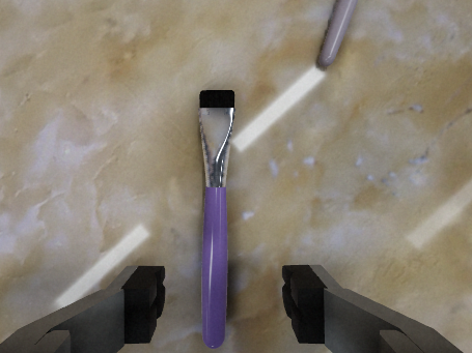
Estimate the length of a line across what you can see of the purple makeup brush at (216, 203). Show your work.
Real size ≈ 13.8 cm
Opposite edges: (216, 90), (216, 347)
Size in the image = 347 - 90 = 257 px
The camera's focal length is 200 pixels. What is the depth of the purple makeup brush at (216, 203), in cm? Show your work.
Distance = focal length * real size / size in the image = 200 * 13.8 / 257 = 10.7 cm
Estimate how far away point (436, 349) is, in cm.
4.1
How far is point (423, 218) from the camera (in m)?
0.118
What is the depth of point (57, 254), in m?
0.120
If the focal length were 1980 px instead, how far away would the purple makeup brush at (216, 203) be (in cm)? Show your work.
Distance = focal length * real size / size in the image = 1980 * 13.8 / 257 = 106.3 cm
